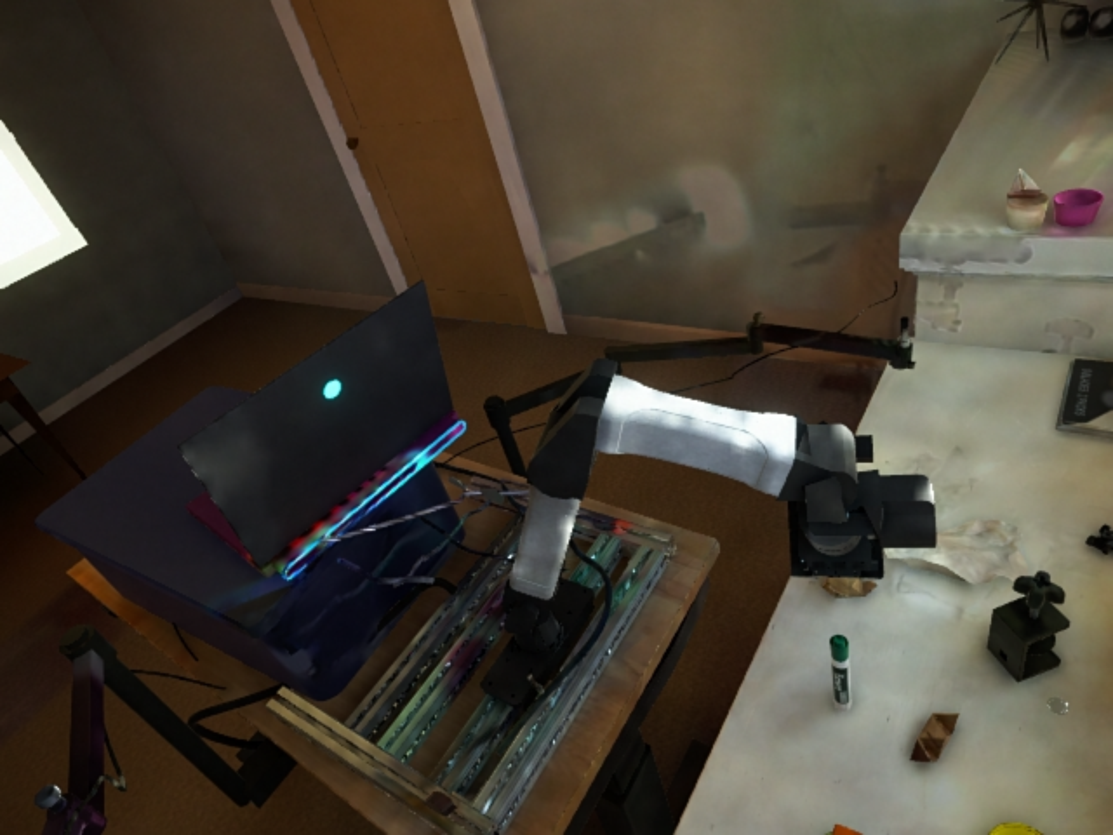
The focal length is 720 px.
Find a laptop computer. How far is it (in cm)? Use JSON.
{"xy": [268, 482], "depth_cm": 91.2}
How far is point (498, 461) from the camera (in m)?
2.705
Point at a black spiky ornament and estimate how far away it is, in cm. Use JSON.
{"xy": [1035, 6], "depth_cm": 155.1}
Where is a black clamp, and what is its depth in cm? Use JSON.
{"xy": [1023, 658], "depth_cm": 73.9}
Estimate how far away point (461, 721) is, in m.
0.991
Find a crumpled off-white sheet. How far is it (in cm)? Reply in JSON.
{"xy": [979, 557], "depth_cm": 85.1}
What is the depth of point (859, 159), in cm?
217.3
